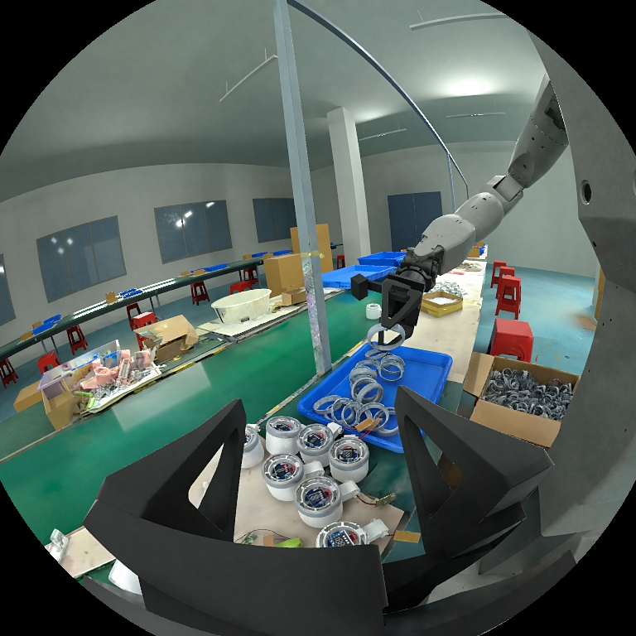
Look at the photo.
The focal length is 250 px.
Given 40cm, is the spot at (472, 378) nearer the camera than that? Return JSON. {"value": false}
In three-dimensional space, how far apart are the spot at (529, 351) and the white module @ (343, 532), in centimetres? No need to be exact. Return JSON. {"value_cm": 140}
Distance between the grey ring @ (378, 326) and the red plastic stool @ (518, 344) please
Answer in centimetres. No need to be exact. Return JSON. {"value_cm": 123}
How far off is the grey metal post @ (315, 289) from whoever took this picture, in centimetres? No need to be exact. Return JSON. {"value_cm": 53}
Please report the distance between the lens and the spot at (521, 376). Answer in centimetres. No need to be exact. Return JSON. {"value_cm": 89}
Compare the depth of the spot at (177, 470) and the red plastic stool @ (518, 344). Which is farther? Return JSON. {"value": "red plastic stool @ (518, 344)"}
